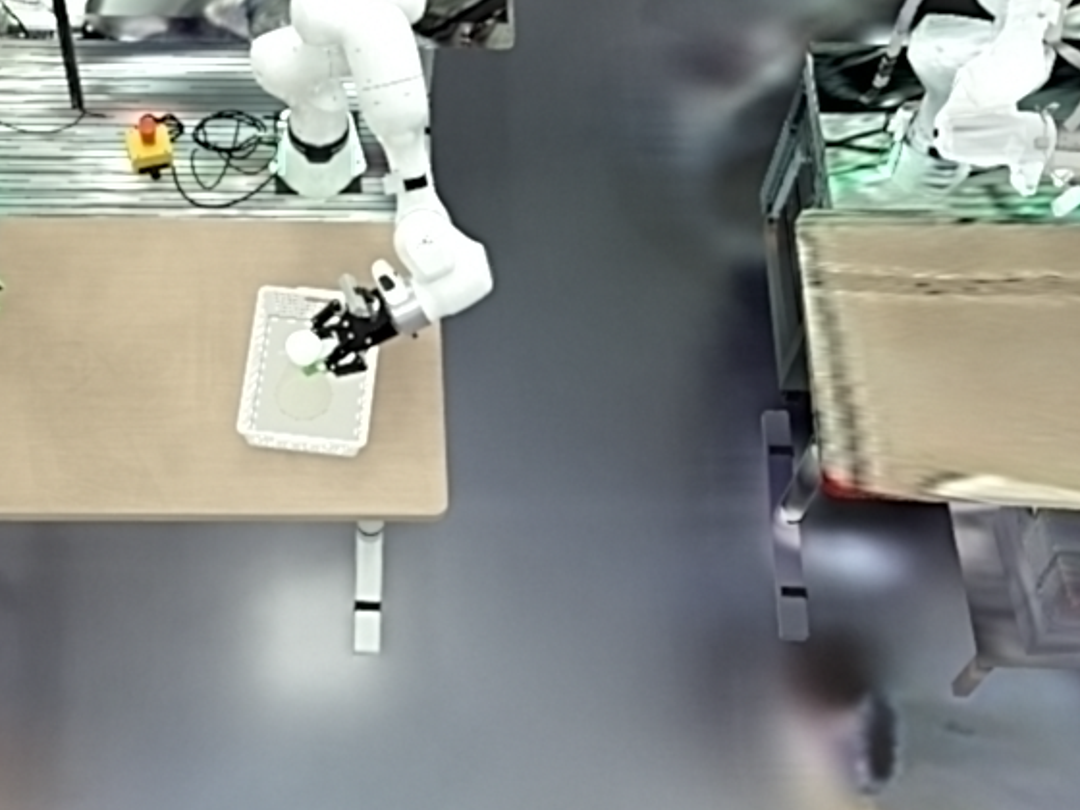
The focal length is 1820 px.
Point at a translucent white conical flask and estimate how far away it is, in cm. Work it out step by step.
Pixel: (311, 402)
Edge pixels: (279, 381), (329, 406)
Size in the image = √((329 - 279)² + (406 - 381)²) = 56 px
Physical size ≈ 9.8 cm
Distance from the camera = focal length · physical size / size in the image = 1820 · 9.8 / 56 = 318.5 cm
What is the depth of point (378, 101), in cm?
287.4
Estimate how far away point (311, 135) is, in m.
3.401
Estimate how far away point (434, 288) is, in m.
2.965
